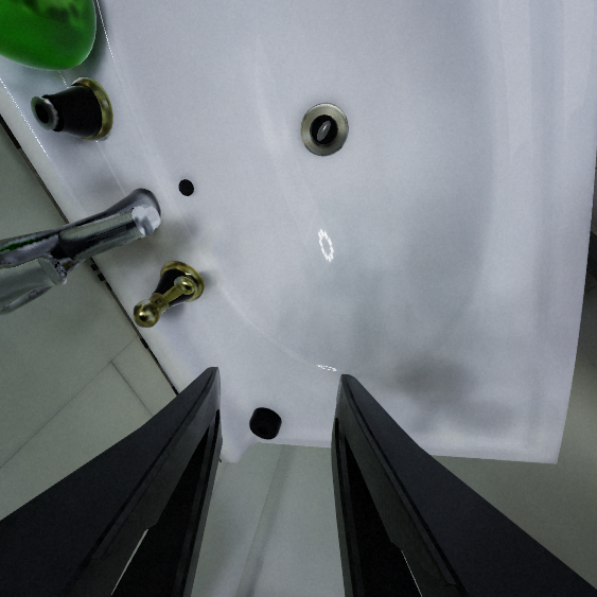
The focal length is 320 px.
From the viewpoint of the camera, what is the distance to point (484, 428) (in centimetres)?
43.6

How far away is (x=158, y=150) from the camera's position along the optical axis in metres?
0.34

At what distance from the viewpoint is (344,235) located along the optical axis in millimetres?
470

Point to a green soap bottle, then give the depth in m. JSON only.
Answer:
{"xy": [22, 12], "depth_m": 0.216}

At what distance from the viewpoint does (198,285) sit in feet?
1.36

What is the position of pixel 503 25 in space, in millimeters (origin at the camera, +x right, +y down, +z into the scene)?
(141, -192, 224)

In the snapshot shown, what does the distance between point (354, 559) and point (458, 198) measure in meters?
0.33

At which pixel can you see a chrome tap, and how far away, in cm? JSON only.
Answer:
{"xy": [48, 265], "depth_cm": 16.8}

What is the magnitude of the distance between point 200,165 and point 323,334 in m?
0.28

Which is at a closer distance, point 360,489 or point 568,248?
point 360,489

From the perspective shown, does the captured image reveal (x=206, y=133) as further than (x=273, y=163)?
No

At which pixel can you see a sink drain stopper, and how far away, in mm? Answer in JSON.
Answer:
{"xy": [323, 121], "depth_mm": 405}

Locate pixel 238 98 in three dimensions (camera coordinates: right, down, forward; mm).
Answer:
(-80, -258, 388)

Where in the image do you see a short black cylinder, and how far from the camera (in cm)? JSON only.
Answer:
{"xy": [266, 420], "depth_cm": 51.6}

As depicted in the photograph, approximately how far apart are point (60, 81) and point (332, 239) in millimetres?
376

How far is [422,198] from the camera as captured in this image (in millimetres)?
381

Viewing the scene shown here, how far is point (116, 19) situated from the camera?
28.0 cm

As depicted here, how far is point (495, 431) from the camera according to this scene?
43.3 cm

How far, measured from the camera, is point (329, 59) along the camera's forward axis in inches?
14.40

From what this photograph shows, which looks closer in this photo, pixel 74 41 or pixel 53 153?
pixel 74 41

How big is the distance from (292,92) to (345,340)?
1.113 feet
